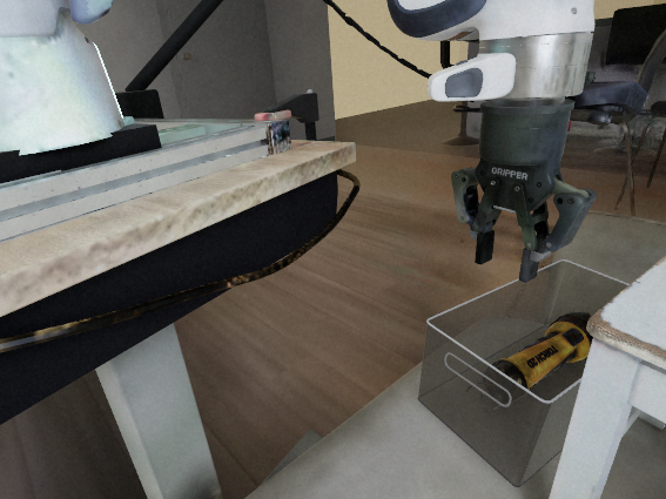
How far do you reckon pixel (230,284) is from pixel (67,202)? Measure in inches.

6 inches.

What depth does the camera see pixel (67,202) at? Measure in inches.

13 inches.

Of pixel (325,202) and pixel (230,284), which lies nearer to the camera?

Pixel (230,284).

